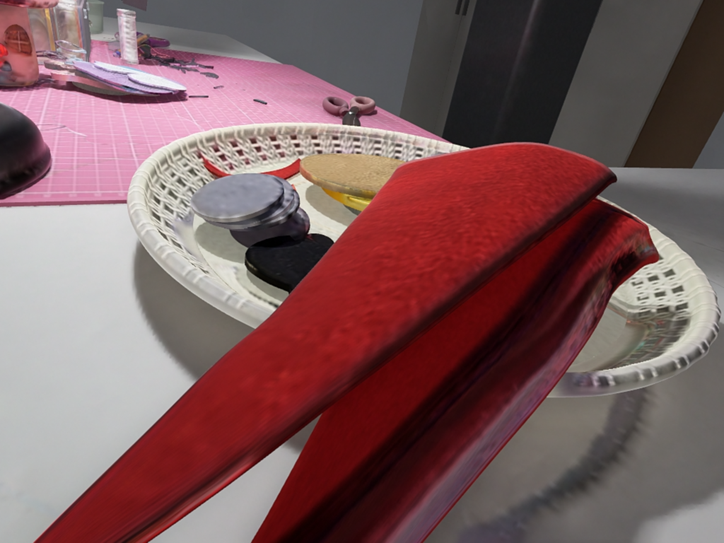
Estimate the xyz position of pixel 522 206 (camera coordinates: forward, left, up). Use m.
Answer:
(0.128, -0.047, 0.019)

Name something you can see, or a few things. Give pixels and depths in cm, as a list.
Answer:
- pink handled scissors (358, 107): 48.8 cm
- white thread spool (131, 56): 52.0 cm

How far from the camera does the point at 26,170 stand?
20.4cm

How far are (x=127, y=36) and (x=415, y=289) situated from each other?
0.576 metres

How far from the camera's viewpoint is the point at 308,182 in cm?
26.4

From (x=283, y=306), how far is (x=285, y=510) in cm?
4.2

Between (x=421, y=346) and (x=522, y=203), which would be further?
(x=522, y=203)

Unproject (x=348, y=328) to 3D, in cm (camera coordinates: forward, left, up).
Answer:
(8.0, 0.2, -1.0)

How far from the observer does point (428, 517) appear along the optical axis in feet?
0.226

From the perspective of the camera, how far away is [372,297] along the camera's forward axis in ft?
0.295

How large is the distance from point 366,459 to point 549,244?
0.097 m

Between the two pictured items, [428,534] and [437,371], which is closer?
[428,534]

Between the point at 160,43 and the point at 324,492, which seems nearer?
the point at 324,492

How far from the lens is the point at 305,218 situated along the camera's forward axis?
19.5 centimetres

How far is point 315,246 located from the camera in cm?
18.1

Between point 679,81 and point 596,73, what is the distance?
290 mm

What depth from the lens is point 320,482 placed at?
7.2cm

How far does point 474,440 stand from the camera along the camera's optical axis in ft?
0.267
